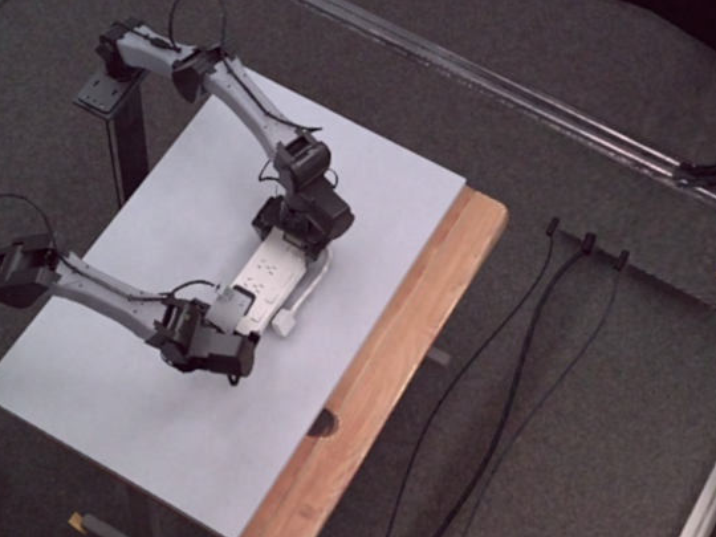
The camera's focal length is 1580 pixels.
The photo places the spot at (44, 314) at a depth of 8.9 feet.
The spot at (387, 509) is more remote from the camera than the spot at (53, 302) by 1.6 feet.
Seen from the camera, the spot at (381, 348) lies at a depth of 9.0 feet.
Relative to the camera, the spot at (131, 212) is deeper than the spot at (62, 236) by 1.5 feet.
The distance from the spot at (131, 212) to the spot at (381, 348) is 1.7 feet.
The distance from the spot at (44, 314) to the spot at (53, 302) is 0.1 feet.
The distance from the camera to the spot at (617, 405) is 11.0 feet.
